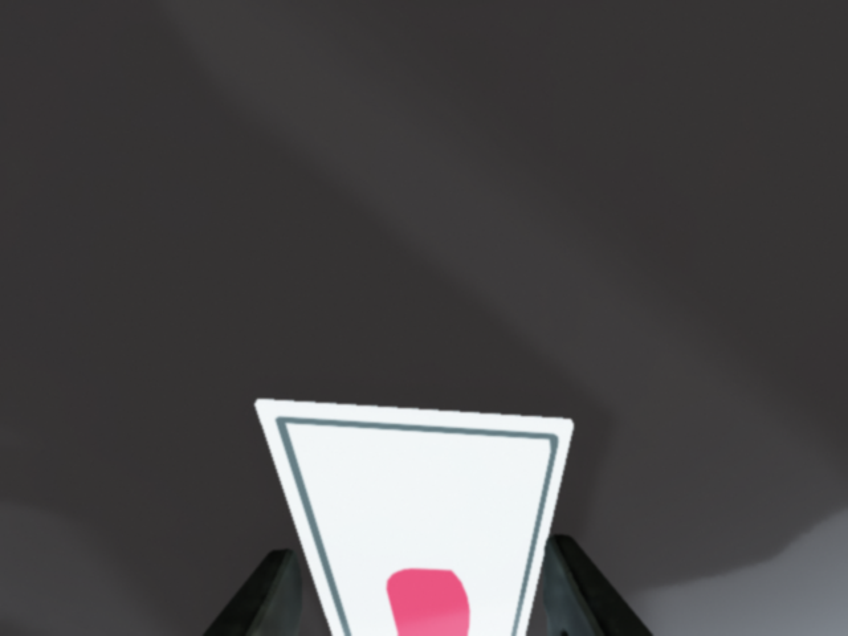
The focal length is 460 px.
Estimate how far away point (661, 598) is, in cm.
10.2
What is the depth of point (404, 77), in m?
0.063
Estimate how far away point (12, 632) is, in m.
0.103
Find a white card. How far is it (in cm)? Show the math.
Pixel: (445, 561)
Edges: (292, 516), (548, 533)
Size in the image = sqrt((548 - 292)^2 + (533 - 516)^2) = 257 px
True size: about 4.9 cm
Distance = focal length * true size / size in the image = 460 * 4.9 / 257 = 8.8 cm
